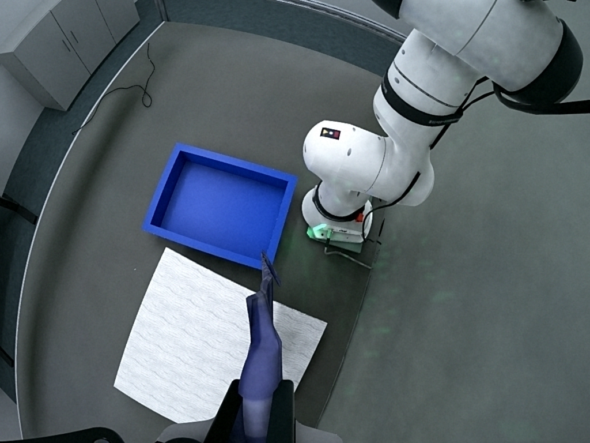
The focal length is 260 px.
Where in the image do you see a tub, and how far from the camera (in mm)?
(227, 214), 739 mm

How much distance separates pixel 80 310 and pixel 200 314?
476 millimetres

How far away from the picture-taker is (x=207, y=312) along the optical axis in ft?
1.941

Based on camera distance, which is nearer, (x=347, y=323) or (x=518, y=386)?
(x=518, y=386)

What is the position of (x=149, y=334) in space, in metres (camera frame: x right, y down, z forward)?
(-0.384, 0.297, 0.554)

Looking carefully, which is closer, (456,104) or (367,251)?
(456,104)

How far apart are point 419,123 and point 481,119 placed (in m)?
0.288

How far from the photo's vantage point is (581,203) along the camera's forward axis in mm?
169

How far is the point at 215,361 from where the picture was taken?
56.8cm

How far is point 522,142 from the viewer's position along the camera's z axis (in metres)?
0.292

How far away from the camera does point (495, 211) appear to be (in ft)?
1.098

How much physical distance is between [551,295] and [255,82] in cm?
101.3

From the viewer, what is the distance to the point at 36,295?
57.1 cm

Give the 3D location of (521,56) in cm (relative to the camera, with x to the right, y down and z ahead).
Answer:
(17.3, -12.6, 11.0)

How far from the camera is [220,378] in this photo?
56.0cm

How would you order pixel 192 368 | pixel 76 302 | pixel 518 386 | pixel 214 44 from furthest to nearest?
pixel 214 44 > pixel 76 302 > pixel 192 368 > pixel 518 386

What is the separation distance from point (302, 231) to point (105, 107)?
3.012 ft

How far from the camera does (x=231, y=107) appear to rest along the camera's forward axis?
2.686ft
